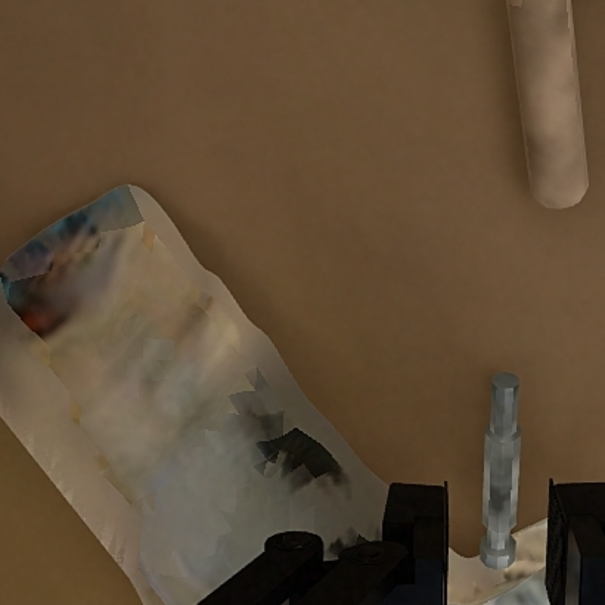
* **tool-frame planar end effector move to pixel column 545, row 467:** right by 1cm and up by 0cm
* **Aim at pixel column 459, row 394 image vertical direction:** up
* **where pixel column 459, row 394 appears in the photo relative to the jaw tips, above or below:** above
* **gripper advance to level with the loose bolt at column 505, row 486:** 1cm
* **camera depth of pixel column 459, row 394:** 18cm
